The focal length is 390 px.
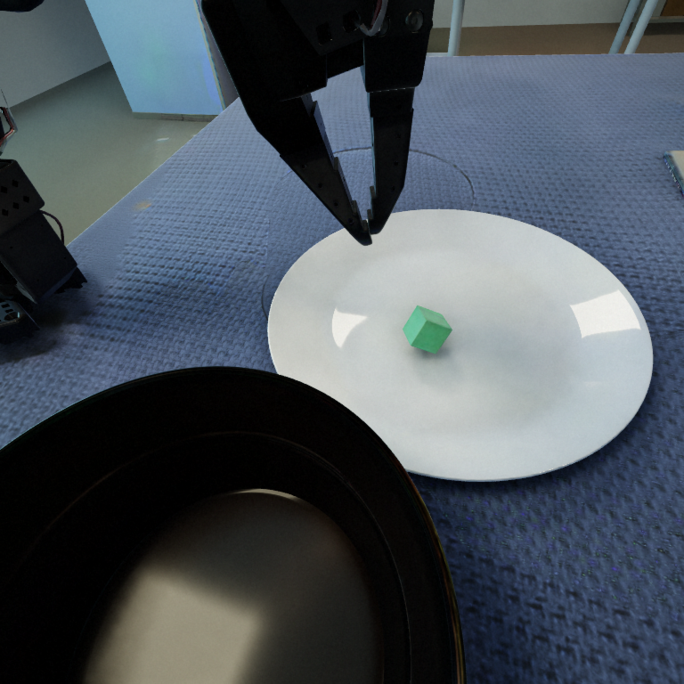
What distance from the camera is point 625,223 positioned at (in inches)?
13.63

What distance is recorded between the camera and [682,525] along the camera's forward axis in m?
0.185

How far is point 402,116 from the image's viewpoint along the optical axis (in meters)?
0.140

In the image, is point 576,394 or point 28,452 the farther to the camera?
point 576,394

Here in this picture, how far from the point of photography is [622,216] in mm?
353

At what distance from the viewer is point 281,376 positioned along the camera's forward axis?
15.2cm

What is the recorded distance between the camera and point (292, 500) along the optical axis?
0.666 ft

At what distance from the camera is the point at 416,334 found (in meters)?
0.243

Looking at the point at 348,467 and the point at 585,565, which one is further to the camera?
the point at 585,565

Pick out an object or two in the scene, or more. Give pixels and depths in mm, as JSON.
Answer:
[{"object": "green cube", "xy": [421, 324], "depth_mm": 241}]

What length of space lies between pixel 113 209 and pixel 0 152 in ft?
0.675

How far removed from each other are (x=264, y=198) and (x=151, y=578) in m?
0.359

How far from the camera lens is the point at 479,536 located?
0.188 m

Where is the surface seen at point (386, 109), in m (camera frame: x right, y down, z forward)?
(0.016, -0.082, 0.138)

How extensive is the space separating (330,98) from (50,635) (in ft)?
2.270

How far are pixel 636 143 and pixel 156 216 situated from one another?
0.541 meters

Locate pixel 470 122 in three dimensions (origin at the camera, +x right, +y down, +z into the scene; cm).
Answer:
(17.1, -29.1, 51.7)

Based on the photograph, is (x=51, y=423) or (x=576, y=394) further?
(x=576, y=394)
